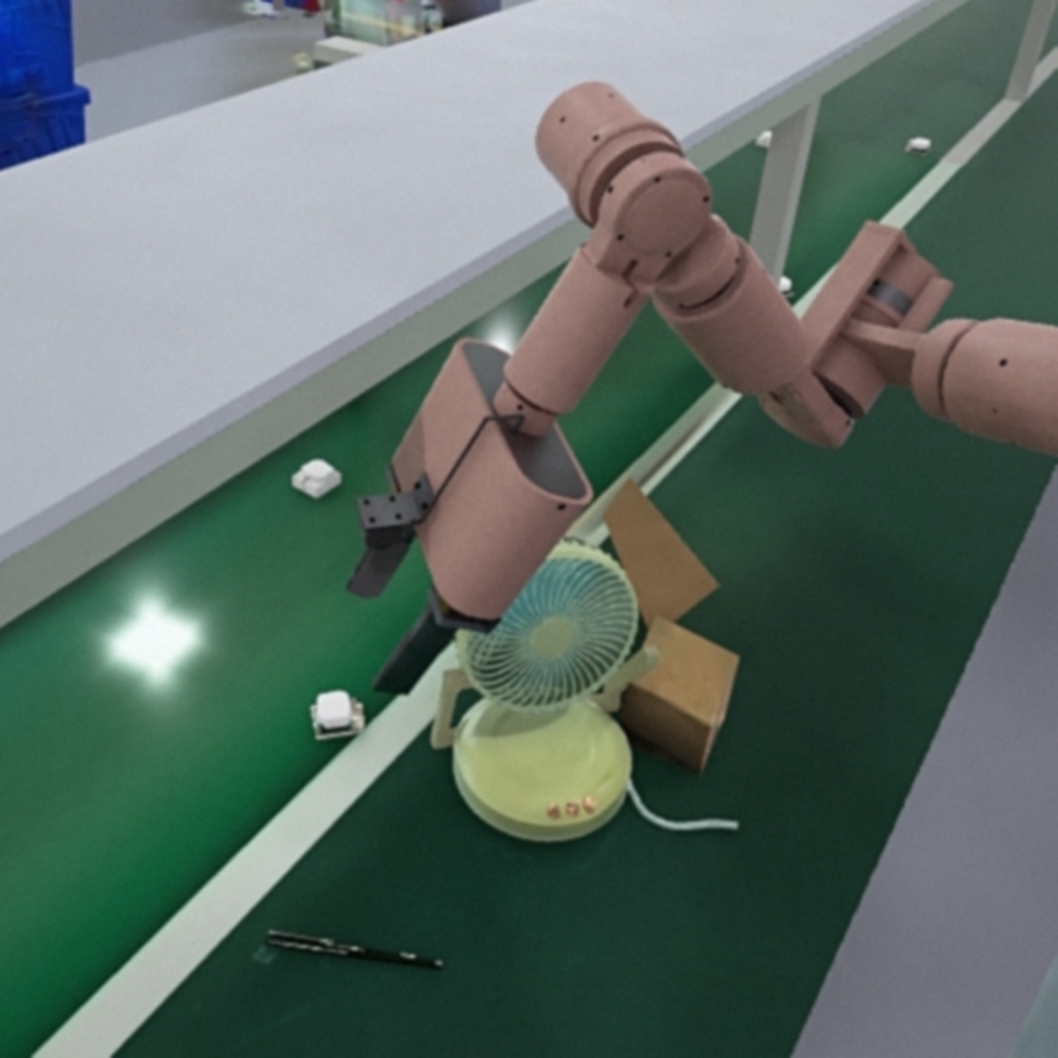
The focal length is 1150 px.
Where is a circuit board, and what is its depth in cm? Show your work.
Pixel: (351, 717)
Edges: (314, 717), (362, 710)
Size in the image = sqrt((362 - 314)^2 + (717 - 710)^2) = 49 px
Real size: about 4.4 cm
Depth = focal length * real size / size in the image = 1150 * 4.4 / 49 = 103.3 cm
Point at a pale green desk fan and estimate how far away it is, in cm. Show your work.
Pixel: (572, 791)
Edges: (509, 832), (582, 541)
Size in the image = sqrt((582 - 509)^2 + (832 - 541)^2) = 300 px
Real size: about 24.2 cm
Depth = focal length * real size / size in the image = 1150 * 24.2 / 300 = 92.8 cm
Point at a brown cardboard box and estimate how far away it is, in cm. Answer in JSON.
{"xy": [690, 665], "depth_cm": 99.6}
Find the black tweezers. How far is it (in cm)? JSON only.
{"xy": [369, 954], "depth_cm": 83.8}
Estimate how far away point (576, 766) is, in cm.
94.3
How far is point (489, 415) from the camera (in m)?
0.64
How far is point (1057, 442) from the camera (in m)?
0.64
